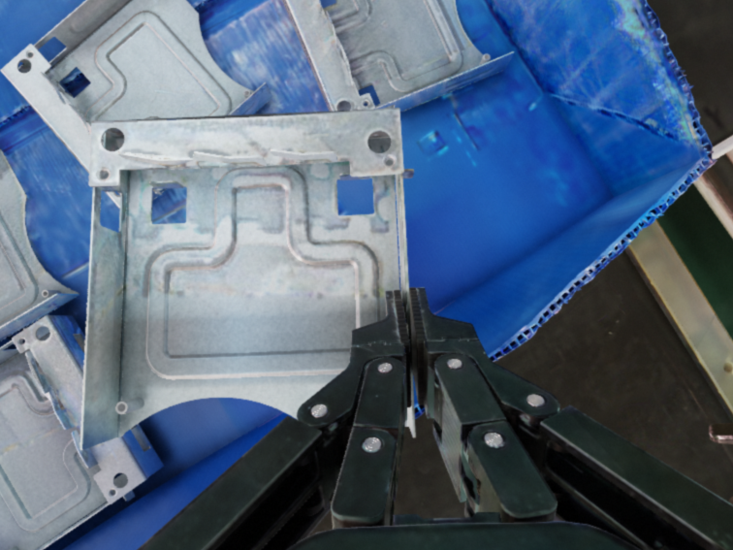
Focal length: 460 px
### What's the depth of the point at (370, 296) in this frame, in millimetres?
Depth: 175 millimetres.

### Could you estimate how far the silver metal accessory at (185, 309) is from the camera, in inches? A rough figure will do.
Roughly 7 inches from the viewpoint.

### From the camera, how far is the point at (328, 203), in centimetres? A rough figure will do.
I'd estimate 18 centimetres.

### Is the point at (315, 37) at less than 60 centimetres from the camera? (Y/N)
Y

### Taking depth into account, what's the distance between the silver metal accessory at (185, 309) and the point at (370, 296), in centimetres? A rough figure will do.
Around 7 centimetres, point to point.

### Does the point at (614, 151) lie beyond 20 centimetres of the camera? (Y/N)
Y

